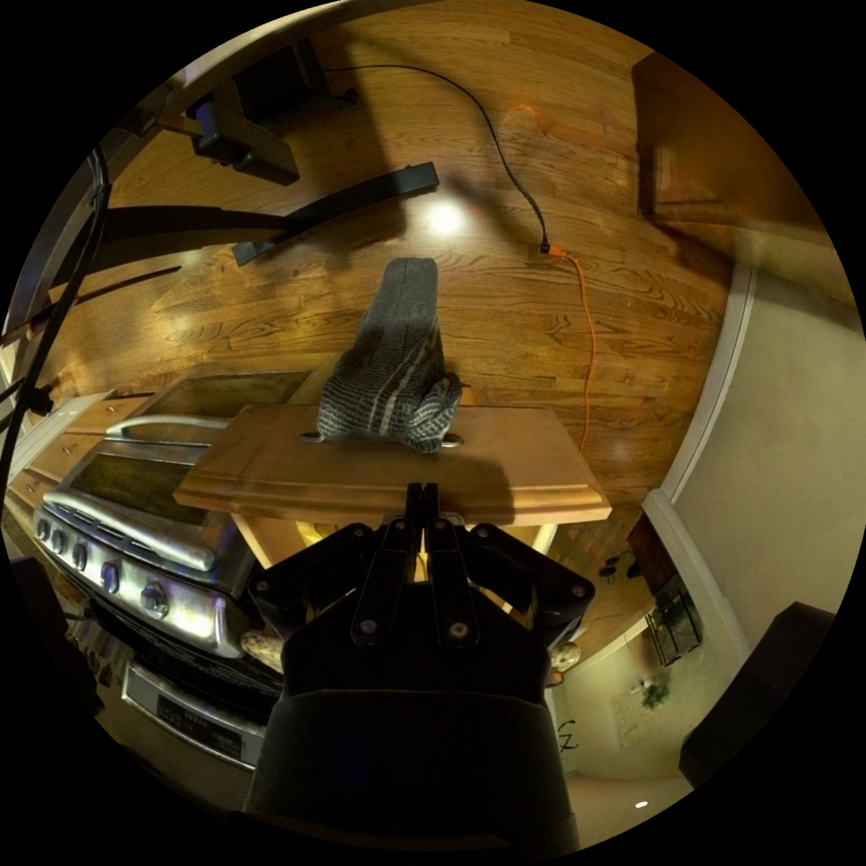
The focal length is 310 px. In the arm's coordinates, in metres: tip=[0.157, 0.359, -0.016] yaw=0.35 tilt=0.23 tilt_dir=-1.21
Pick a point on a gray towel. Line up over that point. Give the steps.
Gray towel: pixel (393, 397)
Going straight down, the gripper lands at: (425, 443)
Gap right in the image ~ -0.021 m
Gap up in the image ~ 0.036 m
Image right, in the arm's axes = (cos(yaw), sin(yaw)) = (cos(0.35), sin(0.35)) = (0.939, 0.343)
Image up, in the arm's axes = (-sin(yaw), cos(yaw)) = (-0.343, 0.939)
Move = gap right * image right + gap up * image up = -0.021 * (0.939, 0.343) + 0.036 * (-0.343, 0.939) = (-0.032, 0.027) m
Target = tip + move = (0.157, 0.359) + (-0.032, 0.027) = (0.125, 0.386) m
Distance to move = sqrt((-0.032)**2 + 0.027**2) = 0.042 m
Lined up before moving (within 0.02 m)? 0.042 >= 0.02, so no
